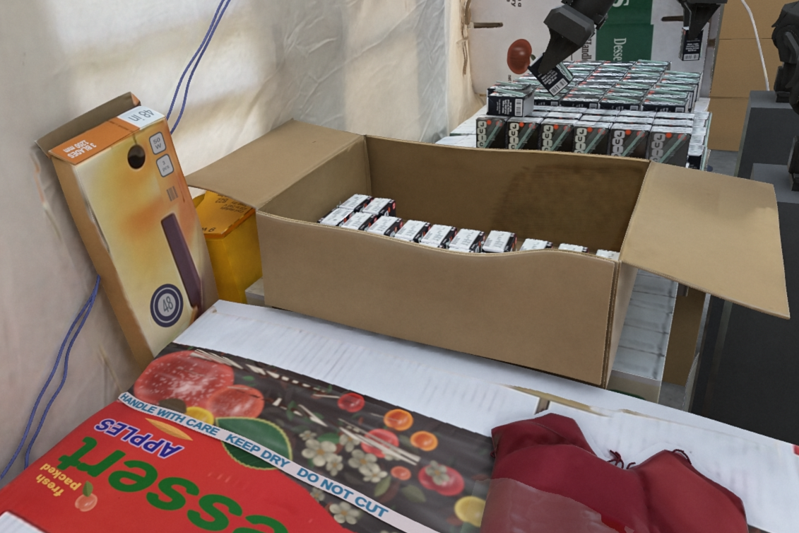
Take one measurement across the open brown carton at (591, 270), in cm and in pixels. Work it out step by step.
Physical span: about 50.0 cm
Endpoints: (258, 233), (786, 292)
Span in pixels = sqrt((786 - 258)^2 + (292 - 233)^2) = 531 px
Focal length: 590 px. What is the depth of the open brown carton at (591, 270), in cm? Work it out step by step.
Depth = focal length * physical span / span in pixels = 590 * 50.0 / 531 = 55.6 cm
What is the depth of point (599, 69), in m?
1.163
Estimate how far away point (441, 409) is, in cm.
54.2
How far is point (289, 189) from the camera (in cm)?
72.3
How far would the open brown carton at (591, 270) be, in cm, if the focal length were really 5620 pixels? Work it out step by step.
Depth = focal length * physical span / span in pixels = 5620 * 50.0 / 531 = 529.2 cm
